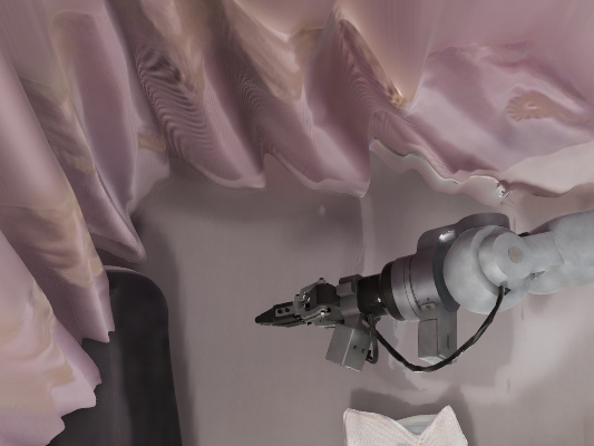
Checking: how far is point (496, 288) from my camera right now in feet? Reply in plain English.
Somewhere near 3.9 ft.
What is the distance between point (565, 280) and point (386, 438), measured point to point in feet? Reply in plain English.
I get 1.2 ft.
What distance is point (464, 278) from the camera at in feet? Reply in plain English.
About 3.9 ft.
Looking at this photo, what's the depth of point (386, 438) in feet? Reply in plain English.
Somewhere near 4.9 ft.
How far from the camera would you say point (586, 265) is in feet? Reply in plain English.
It's about 4.1 ft away.
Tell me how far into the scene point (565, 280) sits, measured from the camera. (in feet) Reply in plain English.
Somewhere near 4.1 ft.
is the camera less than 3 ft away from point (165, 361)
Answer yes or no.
No
